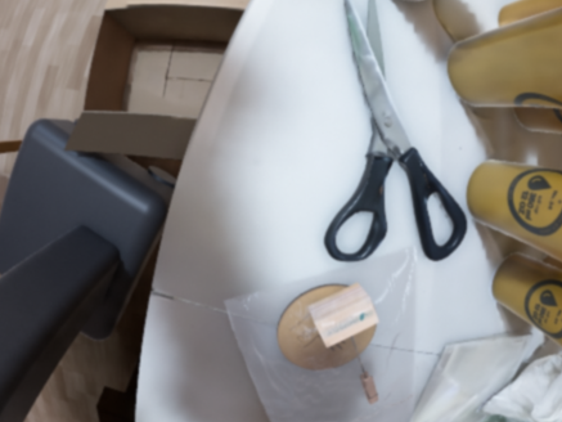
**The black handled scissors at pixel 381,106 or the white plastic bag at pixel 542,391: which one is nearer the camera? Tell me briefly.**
The closer one is the black handled scissors.

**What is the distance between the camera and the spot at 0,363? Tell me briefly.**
Roughly 22.4 cm.

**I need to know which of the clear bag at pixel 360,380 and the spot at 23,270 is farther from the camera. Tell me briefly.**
The spot at 23,270 is the farther one.

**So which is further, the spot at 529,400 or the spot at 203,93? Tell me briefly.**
It would be the spot at 203,93.

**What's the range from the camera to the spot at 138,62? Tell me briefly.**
The spot at 138,62 sits about 78.0 cm away.

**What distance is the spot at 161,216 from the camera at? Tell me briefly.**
Its depth is about 66.8 cm.

